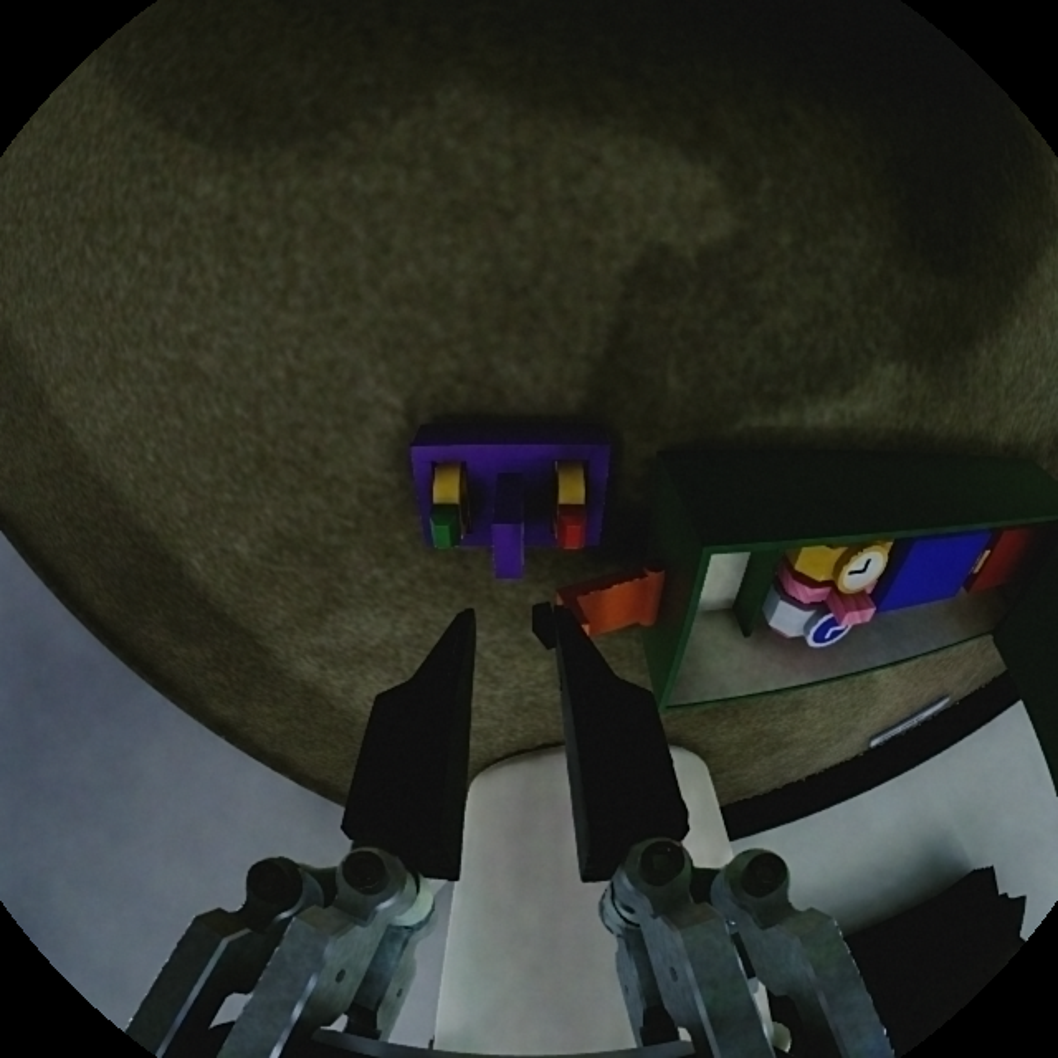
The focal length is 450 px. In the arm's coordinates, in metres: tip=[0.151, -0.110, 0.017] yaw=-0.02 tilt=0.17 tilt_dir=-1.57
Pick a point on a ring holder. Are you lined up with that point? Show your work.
Ring holder: pixel (493, 475)
Where the gripper would land: (516, 551)
Gap right in the picture ≈ -0.008 m
Gap up in the picture ≈ 0.009 m
Picture right, in the arm's axes = (cos(yaw), sin(yaw)) = (cos(-0.02), sin(-0.02)) = (1.000, -0.020)
Picture up, in the arm's axes = (-sin(yaw), cos(yaw)) = (0.020, 1.000)
Move = gap right * picture right + gap up * picture up = -0.008 * (1.000, -0.020) + 0.009 * (0.020, 1.000) = (-0.008, 0.009) m
Goal = tip + move = (0.151, -0.110) + (-0.008, 0.009) = (0.143, -0.101) m
Length of the move = sqrt((-0.008)^2 + 0.009^2) = 0.012 m
Lined up (within 0.02 m)? 0.012 < 0.02, so yes
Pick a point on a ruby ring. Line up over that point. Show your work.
Ruby ring: pixel (566, 490)
Where the gripper would land: (516, 551)
Gap right in the picture ≈ 0.015 m
Gap up in the picture ≈ 0.008 m
Picture right, in the arm's axes = (cos(yaw), sin(yaw)) = (cos(-0.02), sin(-0.02)) = (1.000, -0.020)
Picture up, in the arm's axes = (-sin(yaw), cos(yaw)) = (0.020, 1.000)
Move = gap right * picture right + gap up * picture up = 0.015 * (1.000, -0.020) + 0.008 * (0.020, 1.000) = (0.015, 0.008) m
Goal = tip + move = (0.151, -0.110) + (0.015, 0.008) = (0.166, -0.102) m
Length of the move = sqrt(0.015^2 + 0.008^2) = 0.017 m
Lined up before the move (within 0.02 m)? 0.017 < 0.02, so yes
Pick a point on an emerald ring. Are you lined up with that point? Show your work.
Emerald ring: pixel (443, 514)
Where the gripper would land: (516, 551)
Gap right in the picture ≈ -0.021 m
Gap up in the picture ≈ 0.006 m
Picture right, in the arm's axes = (cos(yaw), sin(yaw)) = (cos(-0.02), sin(-0.02)) = (1.000, -0.020)
Picture up, in the arm's axes = (-sin(yaw), cos(yaw)) = (0.020, 1.000)
Move = gap right * picture right + gap up * picture up = -0.021 * (1.000, -0.020) + 0.006 * (0.020, 1.000) = (-0.021, 0.006) m
Goal = tip + move = (0.151, -0.110) + (-0.021, 0.006) = (0.130, -0.104) m
Length of the move = sqrt((-0.021)^2 + 0.006^2) = 0.022 m
Lined up (within 0.02 m)? 0.022 >= 0.02, so no
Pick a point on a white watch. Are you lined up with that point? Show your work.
White watch: pixel (779, 605)
Where the gripper would land: (516, 551)
Gap right in the picture ≈ 0.106 m
Gap up in the picture ≈ -0.042 m
Picture right, in the arm's axes = (cos(yaw), sin(yaw)) = (cos(-0.02), sin(-0.02)) = (1.000, -0.020)
Picture up, in the arm's axes = (-sin(yaw), cos(yaw)) = (0.020, 1.000)
Move = gap right * picture right + gap up * picture up = 0.106 * (1.000, -0.020) + (-0.042) * (0.020, 1.000) = (0.105, -0.044) m
Goal = tip + move = (0.151, -0.110) + (0.105, -0.044) = (0.256, -0.154) m
Length of the move = sqrt(0.105^2 + (-0.044)^2) = 0.114 m
Lined up (within 0.02 m)? 0.114 >= 0.02, so no
